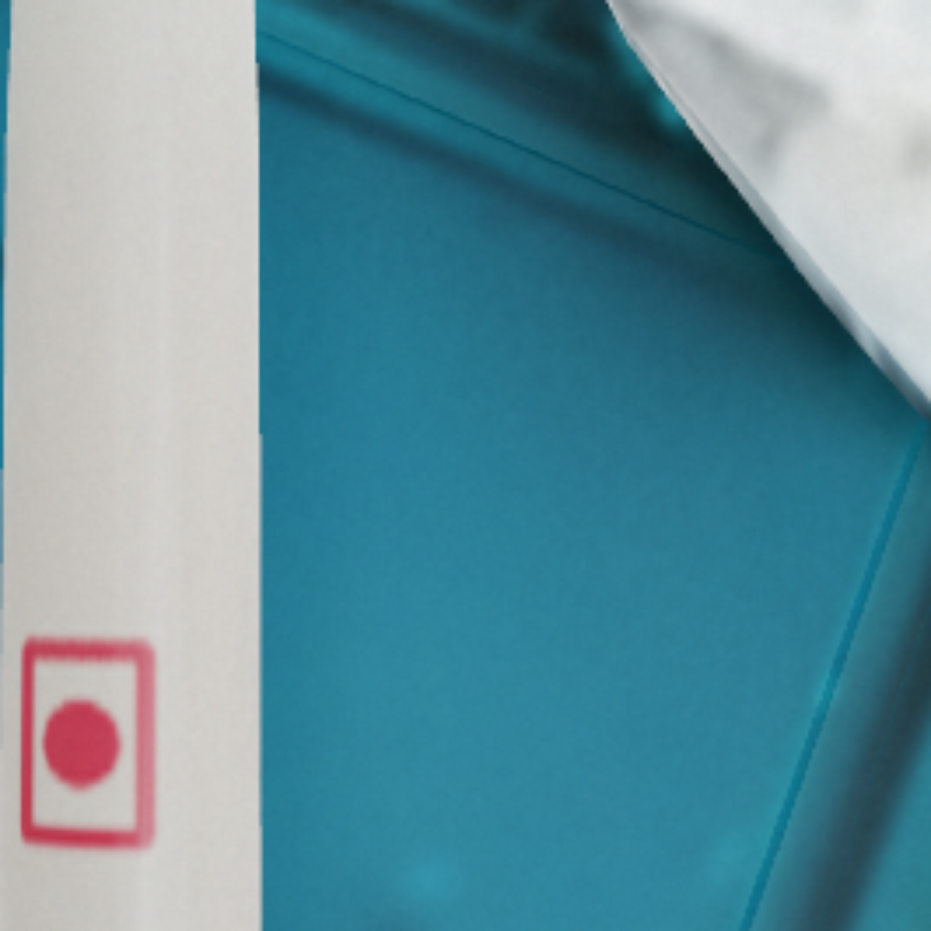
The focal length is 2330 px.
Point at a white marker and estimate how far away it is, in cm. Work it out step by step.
Location: (92, 64)
Edges: (3, 290), (259, 290)
Size in pixels = 259 − 3 = 256 px
Physical size ≈ 1.2 cm
Depth = focal length × physical size ÷ size in pixels = 2330 × 1.2 ÷ 256 = 10.9 cm
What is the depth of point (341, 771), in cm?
15.6
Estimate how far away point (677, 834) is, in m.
0.16
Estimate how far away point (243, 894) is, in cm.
10.6
